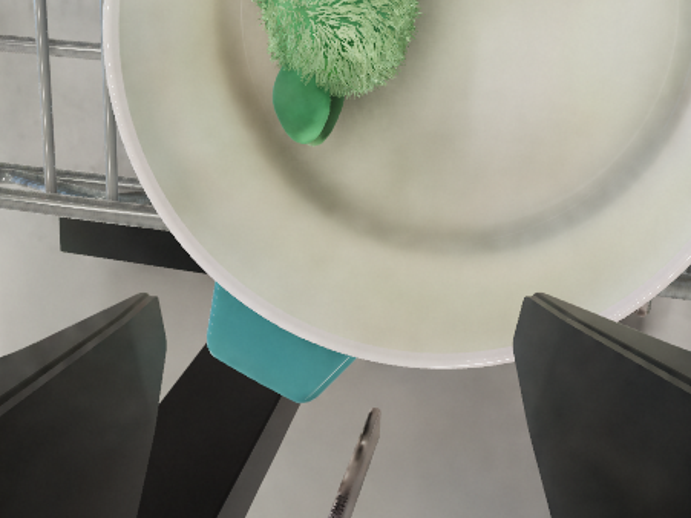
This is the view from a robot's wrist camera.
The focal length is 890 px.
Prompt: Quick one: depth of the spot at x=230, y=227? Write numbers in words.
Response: twenty centimetres

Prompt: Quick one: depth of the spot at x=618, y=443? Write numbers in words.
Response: nine centimetres

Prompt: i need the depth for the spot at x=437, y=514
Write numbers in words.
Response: one hundred thirteen centimetres

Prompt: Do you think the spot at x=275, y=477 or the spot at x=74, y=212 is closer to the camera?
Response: the spot at x=74, y=212

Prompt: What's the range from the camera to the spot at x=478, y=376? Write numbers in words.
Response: one hundred five centimetres

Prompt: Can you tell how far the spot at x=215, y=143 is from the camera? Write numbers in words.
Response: twenty-one centimetres

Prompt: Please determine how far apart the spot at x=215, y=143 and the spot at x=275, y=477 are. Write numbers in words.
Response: one hundred centimetres

